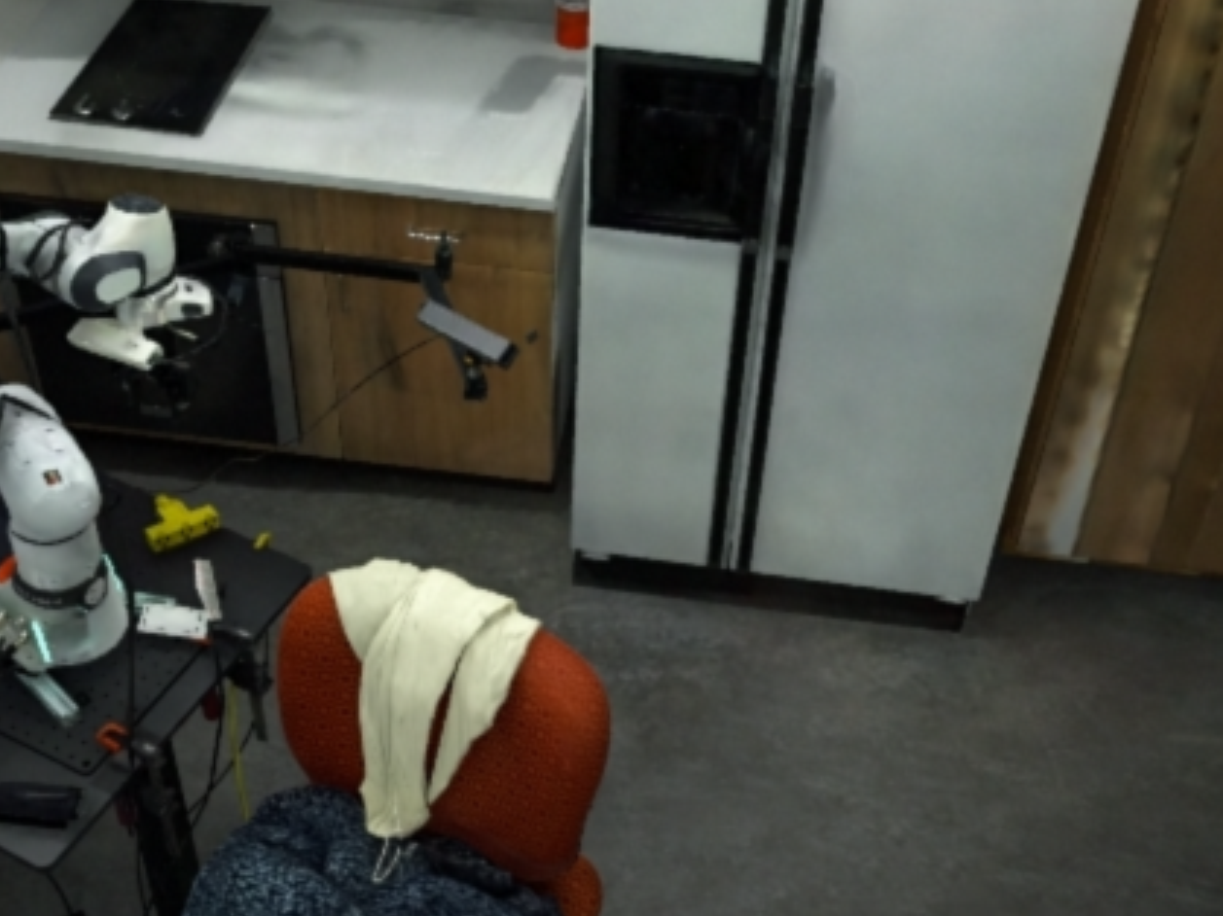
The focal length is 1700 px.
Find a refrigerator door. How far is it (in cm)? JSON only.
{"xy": [1011, 88], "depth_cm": 268.9}
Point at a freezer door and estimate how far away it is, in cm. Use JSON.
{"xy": [678, 74], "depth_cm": 274.1}
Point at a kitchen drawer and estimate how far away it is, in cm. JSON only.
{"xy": [380, 231], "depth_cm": 324.3}
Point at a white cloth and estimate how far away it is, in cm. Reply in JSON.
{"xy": [424, 646], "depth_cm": 226.3}
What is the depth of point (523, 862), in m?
2.372
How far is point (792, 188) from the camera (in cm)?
279.6
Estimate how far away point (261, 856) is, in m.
2.349
